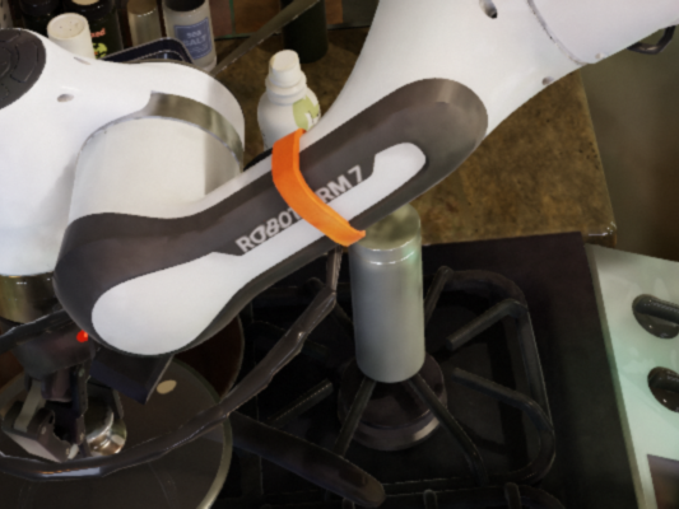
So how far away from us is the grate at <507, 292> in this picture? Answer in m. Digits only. 1.58
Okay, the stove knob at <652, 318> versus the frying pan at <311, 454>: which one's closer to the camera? frying pan
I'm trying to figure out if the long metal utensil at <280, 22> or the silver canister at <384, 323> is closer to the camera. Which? silver canister
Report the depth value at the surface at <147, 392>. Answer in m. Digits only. 1.15
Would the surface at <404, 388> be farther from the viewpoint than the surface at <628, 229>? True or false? False.
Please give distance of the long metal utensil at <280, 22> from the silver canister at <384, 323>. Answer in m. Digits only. 0.40
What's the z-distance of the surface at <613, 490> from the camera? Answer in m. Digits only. 1.48
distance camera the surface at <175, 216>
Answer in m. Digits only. 1.02
